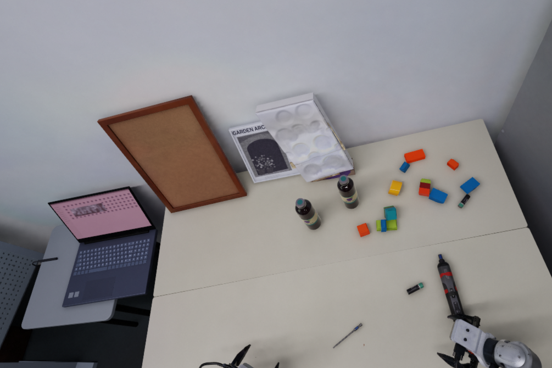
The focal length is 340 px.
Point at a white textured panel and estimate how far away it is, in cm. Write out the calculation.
Pixel: (305, 122)
Edge pixels: (285, 152), (332, 124)
Span in pixels = sqrt((332 - 285)^2 + (152 - 124)^2) = 55 px
Real span: about 17.3 cm
Distance from the camera = focal length * real span / span in pixels = 340 * 17.3 / 55 = 106.9 cm
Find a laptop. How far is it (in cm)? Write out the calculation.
Pixel: (115, 261)
Edge pixels: (97, 192), (115, 299)
Span in pixels = sqrt((115 - 97)^2 + (299 - 192)^2) = 109 px
Real span: about 42.0 cm
Distance from the camera = focal length * real span / span in pixels = 340 * 42.0 / 109 = 131.0 cm
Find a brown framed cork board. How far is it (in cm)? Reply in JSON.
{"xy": [199, 168], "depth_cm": 114.8}
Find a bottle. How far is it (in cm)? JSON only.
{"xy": [350, 193], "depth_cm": 103.2}
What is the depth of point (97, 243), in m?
1.46
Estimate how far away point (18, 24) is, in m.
0.75
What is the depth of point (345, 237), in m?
1.09
